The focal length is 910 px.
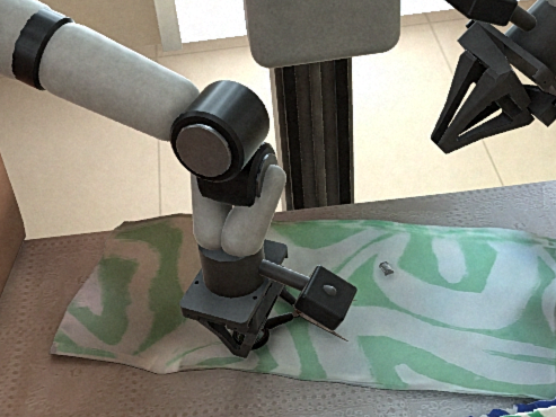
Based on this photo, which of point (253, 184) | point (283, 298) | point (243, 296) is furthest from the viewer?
point (283, 298)

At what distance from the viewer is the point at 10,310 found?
95.4 centimetres

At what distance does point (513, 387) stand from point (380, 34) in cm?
40.7

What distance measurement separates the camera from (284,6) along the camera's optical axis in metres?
0.964

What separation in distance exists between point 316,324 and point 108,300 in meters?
0.223

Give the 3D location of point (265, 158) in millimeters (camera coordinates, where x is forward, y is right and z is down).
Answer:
(748, -10, -41)

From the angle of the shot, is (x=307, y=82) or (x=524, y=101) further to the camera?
(x=307, y=82)

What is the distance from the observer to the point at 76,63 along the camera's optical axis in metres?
0.706

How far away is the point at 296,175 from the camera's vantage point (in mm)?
1273

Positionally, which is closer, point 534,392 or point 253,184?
point 253,184

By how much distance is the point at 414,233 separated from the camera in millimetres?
989

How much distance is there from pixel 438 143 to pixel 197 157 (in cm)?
21.1

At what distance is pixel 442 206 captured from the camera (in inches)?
40.35

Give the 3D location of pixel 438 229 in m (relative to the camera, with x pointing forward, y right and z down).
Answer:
(0.995, 0.175, 0.023)

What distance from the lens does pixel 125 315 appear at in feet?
3.069

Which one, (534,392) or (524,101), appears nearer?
(524,101)

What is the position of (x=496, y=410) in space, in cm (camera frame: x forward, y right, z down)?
(80.4, 19.4, 17.9)

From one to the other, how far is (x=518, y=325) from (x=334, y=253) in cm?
20.5

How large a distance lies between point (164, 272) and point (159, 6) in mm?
1844

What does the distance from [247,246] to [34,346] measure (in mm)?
292

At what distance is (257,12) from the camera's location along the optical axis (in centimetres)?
96.9

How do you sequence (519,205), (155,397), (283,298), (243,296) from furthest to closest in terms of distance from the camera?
(519,205) → (283,298) → (155,397) → (243,296)

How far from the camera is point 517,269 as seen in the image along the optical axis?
3.089 ft
